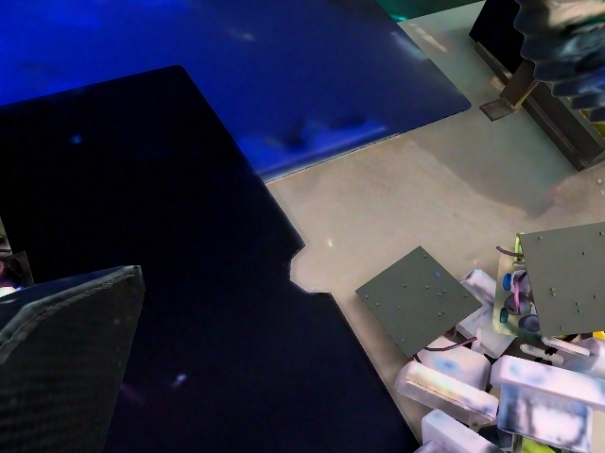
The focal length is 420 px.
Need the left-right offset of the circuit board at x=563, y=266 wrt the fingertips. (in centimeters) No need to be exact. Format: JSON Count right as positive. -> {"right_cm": 10}
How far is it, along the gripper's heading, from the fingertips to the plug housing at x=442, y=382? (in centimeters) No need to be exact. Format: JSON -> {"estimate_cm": 7}
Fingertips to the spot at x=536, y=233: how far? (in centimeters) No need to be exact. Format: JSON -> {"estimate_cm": 14}
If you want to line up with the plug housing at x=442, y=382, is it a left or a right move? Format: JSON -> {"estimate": "right"}
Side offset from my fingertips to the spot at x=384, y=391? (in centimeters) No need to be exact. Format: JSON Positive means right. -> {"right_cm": 3}
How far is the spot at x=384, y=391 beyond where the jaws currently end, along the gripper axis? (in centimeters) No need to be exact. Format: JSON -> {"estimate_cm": 9}
